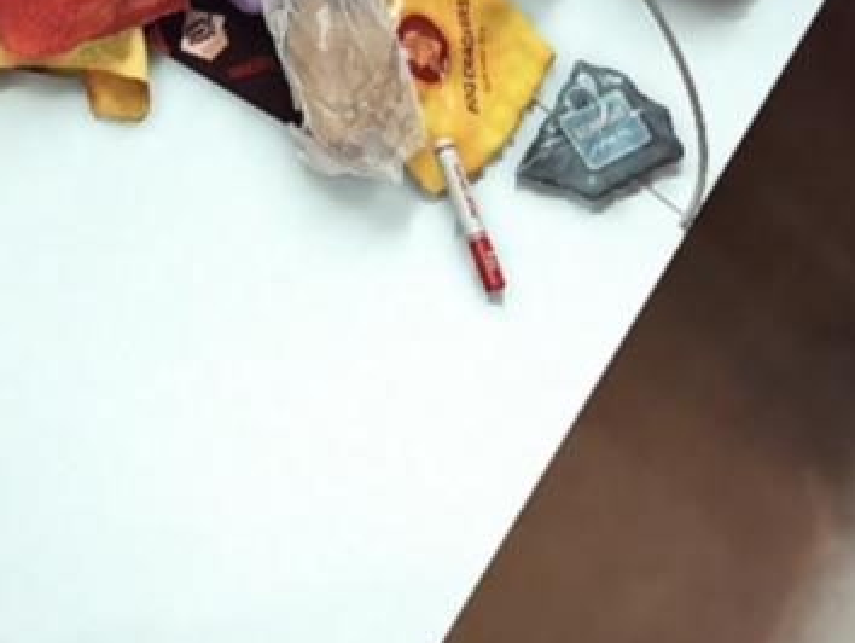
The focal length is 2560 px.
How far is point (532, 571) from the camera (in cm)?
259.8
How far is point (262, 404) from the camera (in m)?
1.641
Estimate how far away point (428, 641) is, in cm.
163.0
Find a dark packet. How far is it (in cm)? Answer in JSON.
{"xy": [629, 141], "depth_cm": 185.2}
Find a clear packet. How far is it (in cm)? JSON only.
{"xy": [349, 25], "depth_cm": 168.3}
